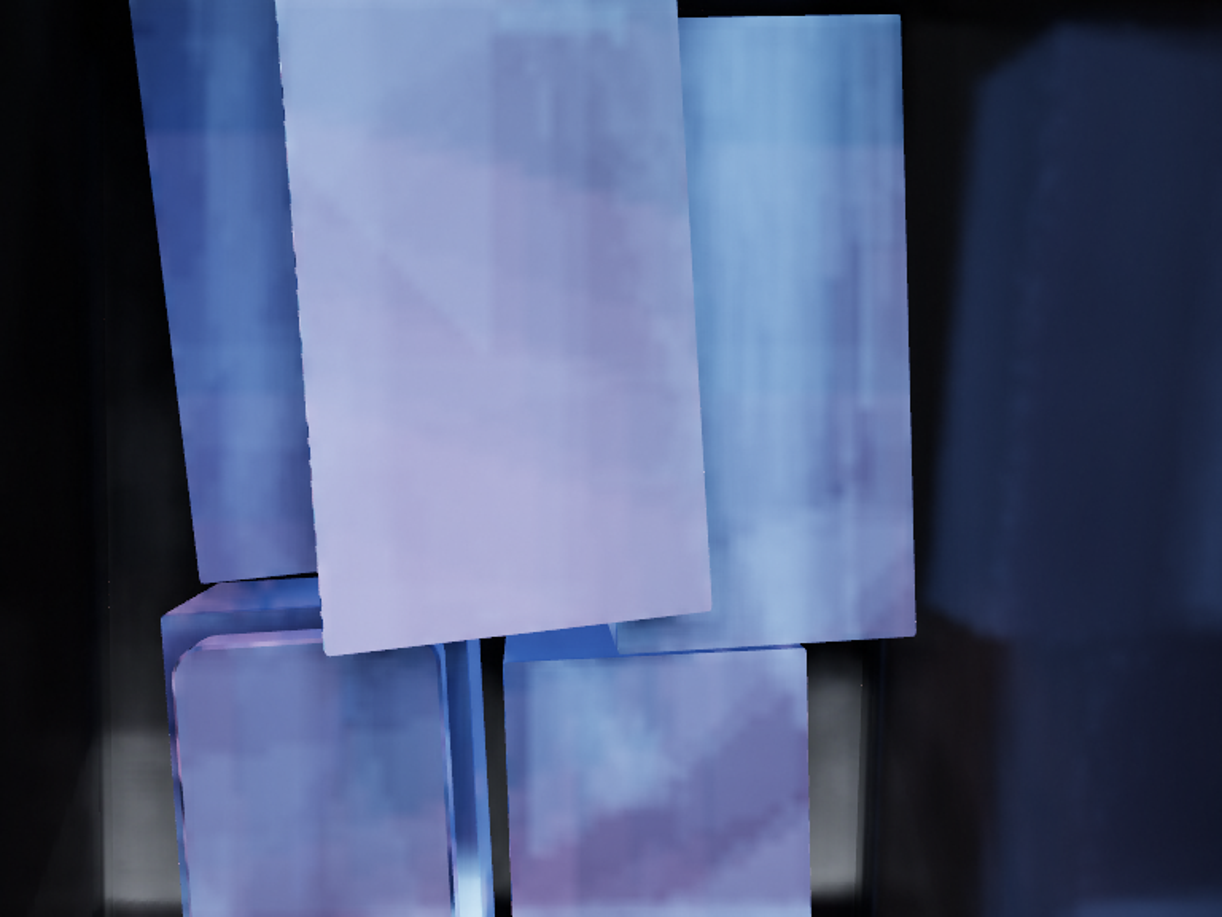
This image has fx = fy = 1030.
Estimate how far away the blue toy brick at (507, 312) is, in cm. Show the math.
Physical size ≈ 3.1 cm
Endpoints: (299, 328), (693, 299)
Size in pixels = √((693 − 299)² + (328 − 299)²) = 395 px
Distance = focal length × physical size ÷ size in pixels = 1030 × 3.1 ÷ 395 = 8.1 cm
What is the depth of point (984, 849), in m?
0.100
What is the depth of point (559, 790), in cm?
10.5
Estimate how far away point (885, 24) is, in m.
0.103
